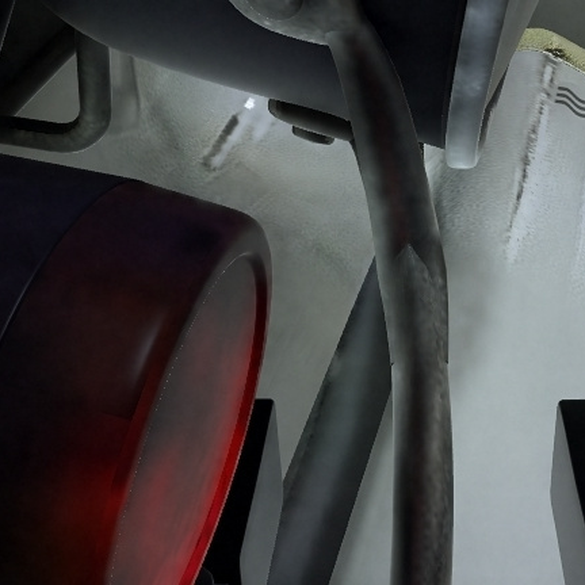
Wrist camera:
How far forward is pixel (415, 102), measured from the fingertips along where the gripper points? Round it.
Estimated 2 centimeters.
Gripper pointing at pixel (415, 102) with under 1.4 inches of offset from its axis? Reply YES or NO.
NO
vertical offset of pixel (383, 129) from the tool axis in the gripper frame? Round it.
Go 5 centimeters up.
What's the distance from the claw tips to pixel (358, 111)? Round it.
It measures 6 centimeters.
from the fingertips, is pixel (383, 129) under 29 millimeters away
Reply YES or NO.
NO
